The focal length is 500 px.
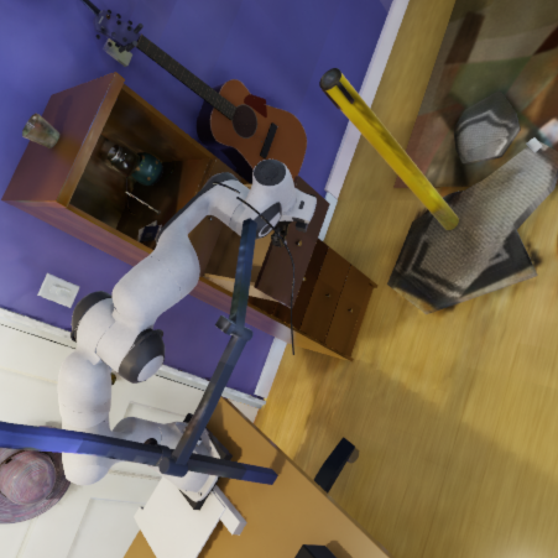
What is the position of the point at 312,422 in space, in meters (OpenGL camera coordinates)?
(0.145, -0.640, -2.254)

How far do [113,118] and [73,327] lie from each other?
0.784 metres

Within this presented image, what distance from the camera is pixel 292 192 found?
1.141 m

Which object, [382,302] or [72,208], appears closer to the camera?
[72,208]

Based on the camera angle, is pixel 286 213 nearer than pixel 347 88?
Yes

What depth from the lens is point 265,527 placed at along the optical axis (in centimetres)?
123.0

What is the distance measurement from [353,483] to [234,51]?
182.6cm

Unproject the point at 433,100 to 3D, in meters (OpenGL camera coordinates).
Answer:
(0.749, 0.871, -2.538)

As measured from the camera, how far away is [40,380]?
163.9 cm

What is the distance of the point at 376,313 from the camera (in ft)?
7.461

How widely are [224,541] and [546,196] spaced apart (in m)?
1.697

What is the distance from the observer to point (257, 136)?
2020 mm

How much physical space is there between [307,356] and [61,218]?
54.43 inches

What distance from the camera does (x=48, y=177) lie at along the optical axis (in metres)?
1.269

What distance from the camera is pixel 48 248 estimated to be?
159.5 cm

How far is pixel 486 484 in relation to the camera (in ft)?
5.790

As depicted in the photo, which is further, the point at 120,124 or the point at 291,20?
the point at 291,20
